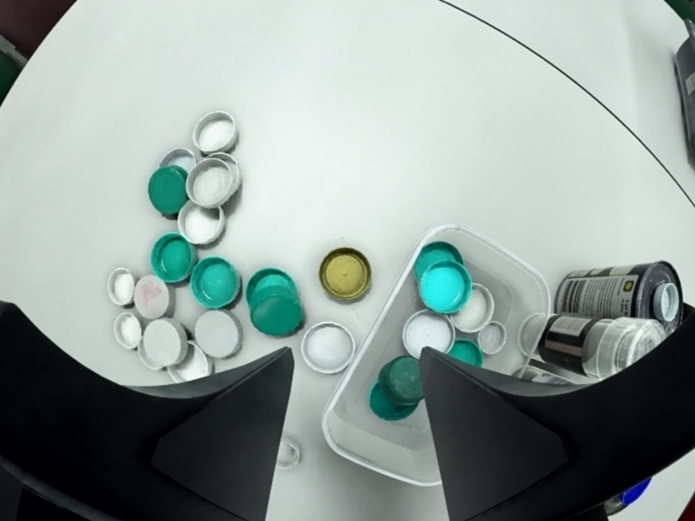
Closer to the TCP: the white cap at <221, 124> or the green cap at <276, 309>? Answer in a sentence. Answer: The green cap is nearest.
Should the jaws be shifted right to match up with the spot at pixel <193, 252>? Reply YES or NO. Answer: NO
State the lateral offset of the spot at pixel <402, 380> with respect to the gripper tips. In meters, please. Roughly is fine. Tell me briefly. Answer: For the spot at pixel <402, 380>: 0.03 m to the right.
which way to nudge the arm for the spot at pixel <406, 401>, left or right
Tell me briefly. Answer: Right, I think.
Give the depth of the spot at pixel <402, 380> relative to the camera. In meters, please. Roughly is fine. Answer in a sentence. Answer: The depth is 0.22 m.
